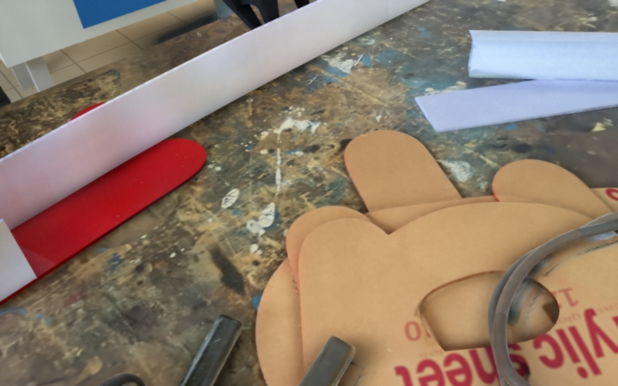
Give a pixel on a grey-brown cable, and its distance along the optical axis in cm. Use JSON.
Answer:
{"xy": [500, 335], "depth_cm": 28.3}

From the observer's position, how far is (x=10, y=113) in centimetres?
55.2

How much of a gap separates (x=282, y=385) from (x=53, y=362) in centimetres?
13.9

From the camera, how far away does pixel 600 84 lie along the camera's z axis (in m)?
0.498

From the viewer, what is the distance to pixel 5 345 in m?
0.347

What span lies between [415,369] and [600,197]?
197 millimetres

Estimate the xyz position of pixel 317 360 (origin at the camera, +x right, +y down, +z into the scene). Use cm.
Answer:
(0.4, 8.5, 28.9)

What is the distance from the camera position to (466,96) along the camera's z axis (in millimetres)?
502

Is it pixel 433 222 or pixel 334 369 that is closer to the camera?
pixel 334 369

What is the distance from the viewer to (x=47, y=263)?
0.391 metres

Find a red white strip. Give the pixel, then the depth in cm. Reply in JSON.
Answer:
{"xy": [82, 202], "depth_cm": 43.7}

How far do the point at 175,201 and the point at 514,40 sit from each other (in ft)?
1.035

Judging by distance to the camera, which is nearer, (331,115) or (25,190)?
(25,190)

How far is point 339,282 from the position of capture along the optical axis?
1.135 feet

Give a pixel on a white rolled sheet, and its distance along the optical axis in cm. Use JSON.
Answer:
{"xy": [512, 47], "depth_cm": 49.1}

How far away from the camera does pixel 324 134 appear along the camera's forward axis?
48.4cm

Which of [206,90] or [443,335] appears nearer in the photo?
[443,335]

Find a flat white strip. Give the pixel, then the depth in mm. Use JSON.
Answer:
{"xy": [484, 107], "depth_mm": 487}

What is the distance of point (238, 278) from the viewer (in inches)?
14.64

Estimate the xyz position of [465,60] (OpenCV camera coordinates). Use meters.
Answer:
(0.153, -0.129, 0.555)

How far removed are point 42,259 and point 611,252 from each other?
371 millimetres
